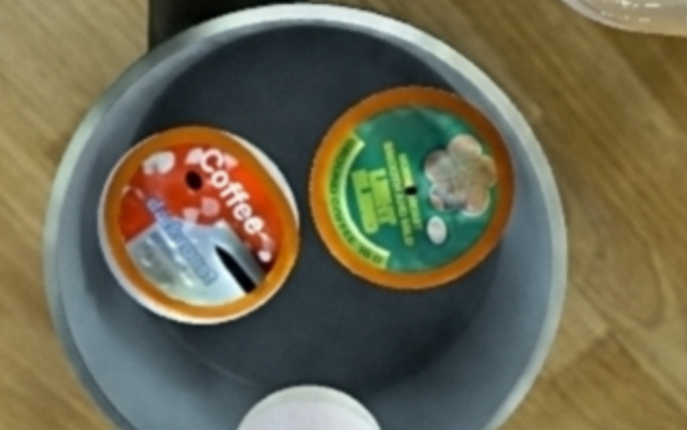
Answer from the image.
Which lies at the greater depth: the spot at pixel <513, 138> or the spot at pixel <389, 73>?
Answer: the spot at pixel <389, 73>
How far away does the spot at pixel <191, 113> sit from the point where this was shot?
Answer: 25.0 centimetres
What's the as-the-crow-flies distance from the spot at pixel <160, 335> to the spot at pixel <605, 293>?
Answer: 14.0 centimetres
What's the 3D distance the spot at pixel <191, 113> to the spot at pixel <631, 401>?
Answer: 16.9 centimetres
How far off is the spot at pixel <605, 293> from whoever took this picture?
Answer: 26.7 centimetres
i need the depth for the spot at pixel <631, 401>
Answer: 27.6 centimetres
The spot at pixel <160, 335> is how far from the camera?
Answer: 25.9 centimetres
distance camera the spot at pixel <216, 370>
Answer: 26.5 centimetres
